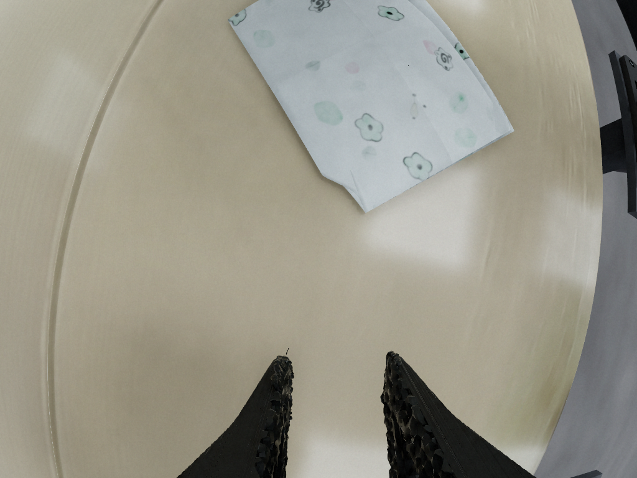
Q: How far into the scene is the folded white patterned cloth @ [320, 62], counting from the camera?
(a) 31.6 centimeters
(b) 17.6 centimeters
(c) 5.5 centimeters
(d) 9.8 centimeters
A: b
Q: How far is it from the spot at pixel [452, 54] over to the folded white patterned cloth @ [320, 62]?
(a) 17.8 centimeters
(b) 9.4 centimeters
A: b
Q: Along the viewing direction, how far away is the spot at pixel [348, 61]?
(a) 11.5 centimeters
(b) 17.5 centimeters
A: b
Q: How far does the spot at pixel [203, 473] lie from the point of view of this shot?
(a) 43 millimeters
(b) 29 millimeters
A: a
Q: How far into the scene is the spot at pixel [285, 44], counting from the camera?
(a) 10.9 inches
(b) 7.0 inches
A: b
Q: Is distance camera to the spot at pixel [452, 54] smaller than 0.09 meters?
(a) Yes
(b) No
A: b
